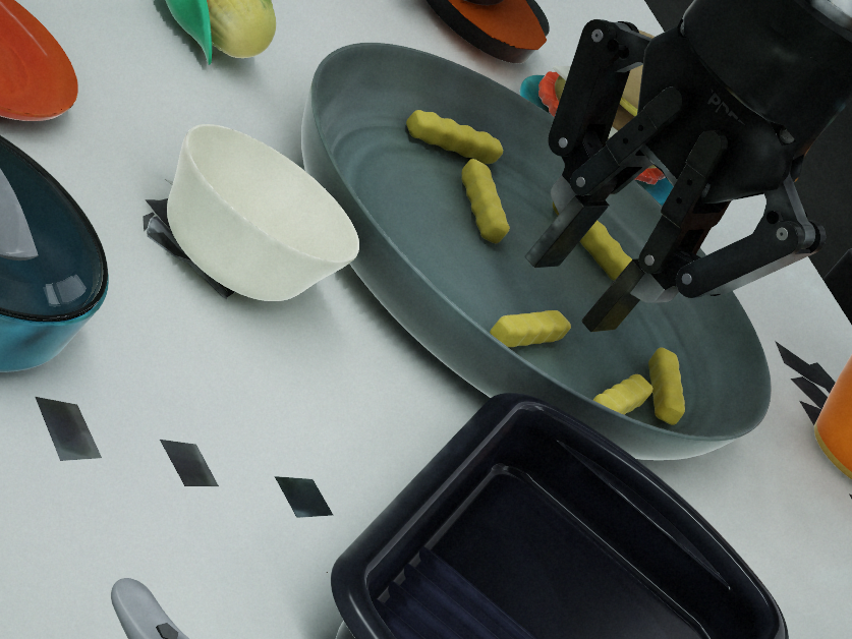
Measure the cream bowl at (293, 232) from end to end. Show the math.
Real size ≈ 7.1 cm
Edges: (178, 164), (327, 276)
Size in pixels = sqrt((327 - 178)^2 + (276 - 164)^2) = 186 px
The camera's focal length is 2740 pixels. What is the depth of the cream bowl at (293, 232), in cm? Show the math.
Distance = focal length * real size / size in pixels = 2740 * 7.1 / 186 = 104.6 cm
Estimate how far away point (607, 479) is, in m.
1.103
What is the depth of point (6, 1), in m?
1.115
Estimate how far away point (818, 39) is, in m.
1.071
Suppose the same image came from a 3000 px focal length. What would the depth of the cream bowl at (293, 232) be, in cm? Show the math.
Distance = focal length * real size / size in pixels = 3000 * 7.1 / 186 = 114.5 cm
